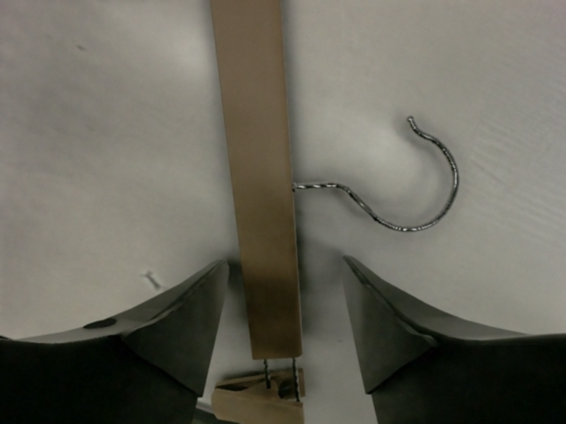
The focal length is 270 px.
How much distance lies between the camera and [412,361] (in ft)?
0.217

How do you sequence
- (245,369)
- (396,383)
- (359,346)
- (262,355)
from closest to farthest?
(396,383), (359,346), (262,355), (245,369)

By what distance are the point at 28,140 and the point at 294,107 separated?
0.133 metres

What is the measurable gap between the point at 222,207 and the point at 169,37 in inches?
3.25

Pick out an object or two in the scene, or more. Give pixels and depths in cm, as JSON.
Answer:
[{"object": "empty wooden hanger", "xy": [258, 23], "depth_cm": 10.9}]

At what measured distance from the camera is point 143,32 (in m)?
0.124

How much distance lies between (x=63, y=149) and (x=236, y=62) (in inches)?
3.89

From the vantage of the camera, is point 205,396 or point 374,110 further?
point 205,396

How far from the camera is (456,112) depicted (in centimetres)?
13.4

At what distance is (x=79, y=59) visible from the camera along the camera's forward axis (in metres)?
0.126

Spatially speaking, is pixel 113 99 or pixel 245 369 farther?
pixel 245 369

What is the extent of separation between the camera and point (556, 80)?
0.430 ft

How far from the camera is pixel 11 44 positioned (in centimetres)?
12.4

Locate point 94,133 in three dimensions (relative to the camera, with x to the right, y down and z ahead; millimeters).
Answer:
(-94, -39, 134)

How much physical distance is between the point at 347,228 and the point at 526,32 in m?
0.123

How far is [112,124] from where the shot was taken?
0.133 meters

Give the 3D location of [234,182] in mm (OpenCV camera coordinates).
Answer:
(-22, -14, 125)

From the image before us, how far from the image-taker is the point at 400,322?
2.90 inches
